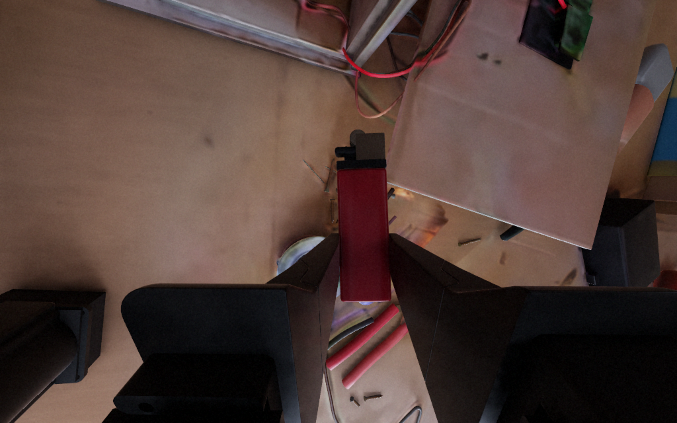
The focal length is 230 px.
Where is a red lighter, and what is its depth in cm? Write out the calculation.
Pixel: (356, 221)
Edges: (359, 129), (366, 301)
Size in pixels = sqrt((366 - 359)^2 + (301 - 129)^2) = 172 px
Actual size: about 8.0 cm
Distance from the camera = focal length * actual size / size in pixels = 230 * 8.0 / 172 = 10.7 cm
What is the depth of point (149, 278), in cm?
20.5
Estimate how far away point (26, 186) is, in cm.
17.2
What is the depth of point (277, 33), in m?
0.188
